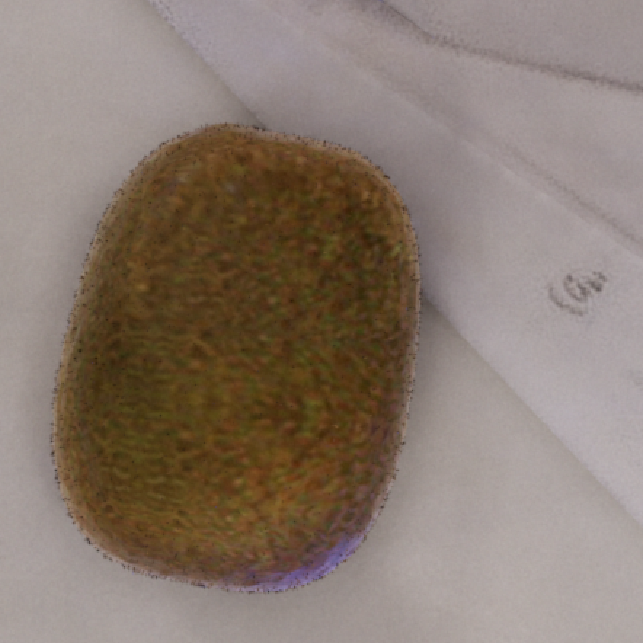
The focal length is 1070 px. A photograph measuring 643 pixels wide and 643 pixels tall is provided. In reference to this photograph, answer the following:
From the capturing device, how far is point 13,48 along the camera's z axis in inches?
7.82

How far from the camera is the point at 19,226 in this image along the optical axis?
0.20 metres

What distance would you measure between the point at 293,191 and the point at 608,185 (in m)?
0.07

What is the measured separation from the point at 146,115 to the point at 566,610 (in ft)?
0.38

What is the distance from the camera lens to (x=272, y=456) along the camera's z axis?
0.14 metres

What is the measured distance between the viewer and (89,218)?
19.5 cm

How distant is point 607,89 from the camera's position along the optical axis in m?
0.19

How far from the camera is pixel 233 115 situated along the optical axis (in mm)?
195

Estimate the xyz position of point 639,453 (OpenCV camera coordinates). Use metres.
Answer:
(0.054, 0.022, 0.183)

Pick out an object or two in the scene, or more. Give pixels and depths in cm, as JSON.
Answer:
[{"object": "brown kiwi", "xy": [304, 380], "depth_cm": 13.7}]

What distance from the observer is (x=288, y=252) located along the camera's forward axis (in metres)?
0.14

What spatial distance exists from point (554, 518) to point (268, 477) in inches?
2.70

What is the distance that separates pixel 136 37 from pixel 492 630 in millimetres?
124

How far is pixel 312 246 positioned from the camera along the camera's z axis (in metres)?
0.14

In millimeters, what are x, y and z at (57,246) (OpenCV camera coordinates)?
(-48, -14, 195)

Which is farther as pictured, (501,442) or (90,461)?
(501,442)
